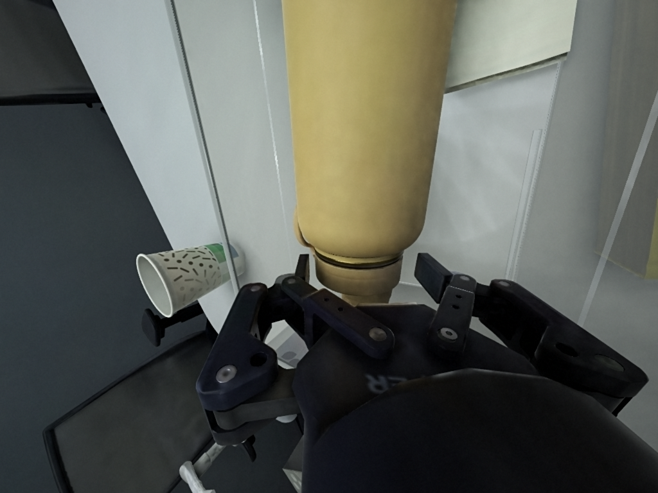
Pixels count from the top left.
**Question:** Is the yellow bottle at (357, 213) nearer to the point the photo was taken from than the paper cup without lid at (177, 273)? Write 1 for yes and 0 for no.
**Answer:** 1

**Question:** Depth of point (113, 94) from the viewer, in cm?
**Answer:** 40.9 cm.

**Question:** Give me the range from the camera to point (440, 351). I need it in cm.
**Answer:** I'd estimate 6.8 cm.

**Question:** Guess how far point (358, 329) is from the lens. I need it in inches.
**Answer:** Depth: 2.8 in.

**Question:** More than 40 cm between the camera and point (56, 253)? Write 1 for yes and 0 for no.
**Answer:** 1

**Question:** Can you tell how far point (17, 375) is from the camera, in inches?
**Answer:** I'd estimate 32.0 in.

